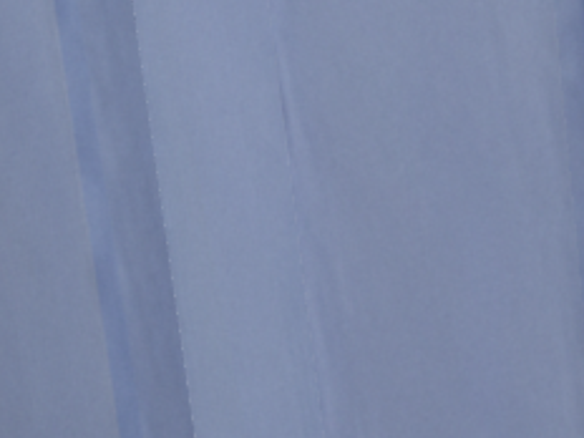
<question>What's the camera-distance offset of the surface at (122, 313) beyond the surface at (273, 36)?</question>
<answer>The gap is 0.163 m.</answer>
<question>Tell me by how much the surface at (41, 250) is farther from the camera than the surface at (484, 388).</question>
<answer>The gap is 0.208 m.</answer>
<question>How far back from the lens is the surface at (424, 247)?</question>
<answer>Somewhere near 0.731 m.</answer>
<question>Tell me the distance from the viewpoint to the surface at (434, 237).</question>
<answer>The surface at (434, 237) sits about 0.727 m away.</answer>
